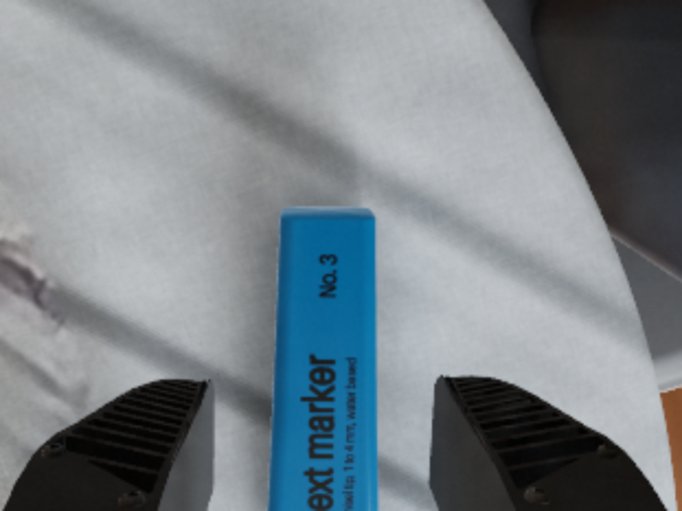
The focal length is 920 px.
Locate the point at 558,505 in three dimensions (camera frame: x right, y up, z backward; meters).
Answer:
(0.031, -0.036, -0.136)

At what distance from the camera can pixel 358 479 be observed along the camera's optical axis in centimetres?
21.1

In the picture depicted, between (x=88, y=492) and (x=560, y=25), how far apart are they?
49.0 cm

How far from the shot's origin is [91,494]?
137 millimetres

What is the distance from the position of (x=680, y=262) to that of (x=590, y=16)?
140 millimetres

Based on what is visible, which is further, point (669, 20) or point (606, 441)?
point (669, 20)

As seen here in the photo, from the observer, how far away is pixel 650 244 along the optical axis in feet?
1.727

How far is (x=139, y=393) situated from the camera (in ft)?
0.573

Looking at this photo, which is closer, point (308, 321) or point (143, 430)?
point (143, 430)

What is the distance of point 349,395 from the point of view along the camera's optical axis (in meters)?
0.206

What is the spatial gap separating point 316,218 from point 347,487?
63mm

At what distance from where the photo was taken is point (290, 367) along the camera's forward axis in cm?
20.4

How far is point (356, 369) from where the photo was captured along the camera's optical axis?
0.673 ft

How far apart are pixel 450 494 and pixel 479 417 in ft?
0.063

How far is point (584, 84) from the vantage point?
1.802 feet

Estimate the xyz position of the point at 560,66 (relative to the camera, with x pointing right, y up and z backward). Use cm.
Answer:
(13.8, 11.9, -58.9)
